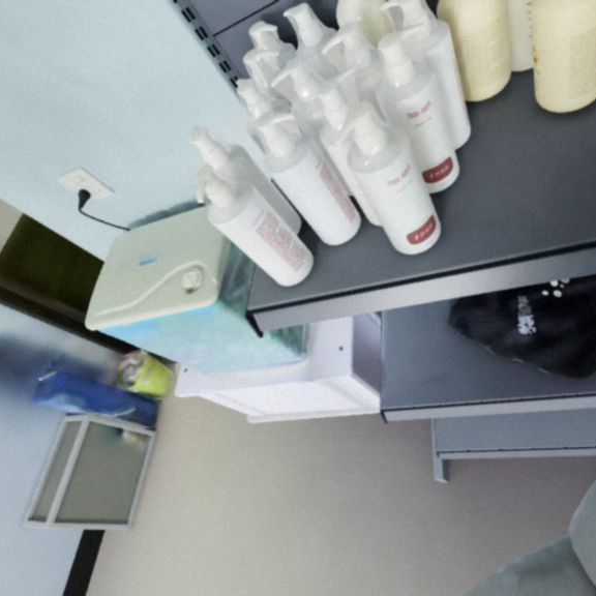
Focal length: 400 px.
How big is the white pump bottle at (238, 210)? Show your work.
Actual size ~ 17.5 cm
Edge pixels: (197, 169), (305, 277)
Apparent size = sqrt((305 - 197)**2 + (277 - 169)**2) = 153 px
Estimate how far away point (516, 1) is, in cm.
45.0
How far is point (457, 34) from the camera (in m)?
0.452
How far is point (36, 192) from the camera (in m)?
0.956
